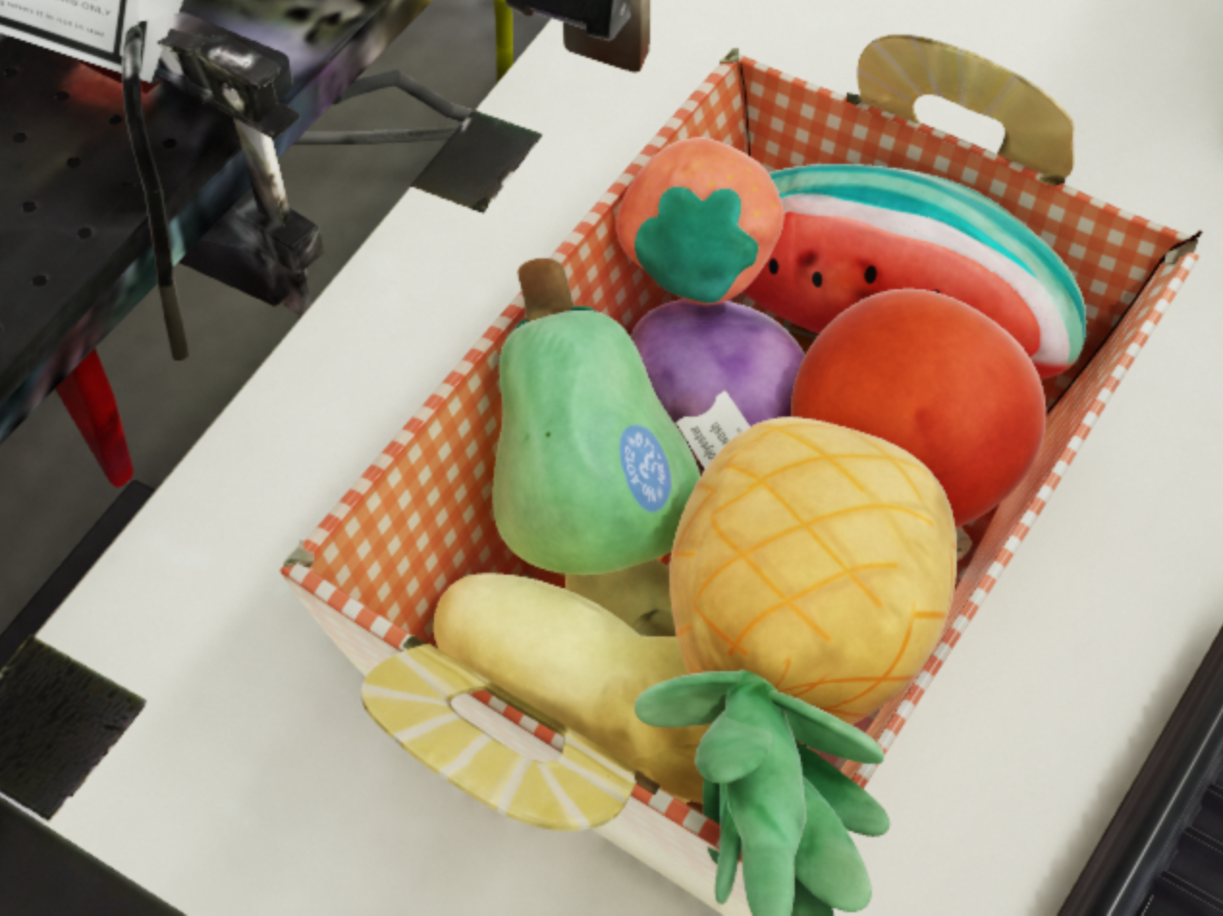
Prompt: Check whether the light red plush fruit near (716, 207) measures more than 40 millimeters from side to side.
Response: Yep

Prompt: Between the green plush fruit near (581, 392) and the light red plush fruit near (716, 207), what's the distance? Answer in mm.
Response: 84

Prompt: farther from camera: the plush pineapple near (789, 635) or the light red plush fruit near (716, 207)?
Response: light red plush fruit

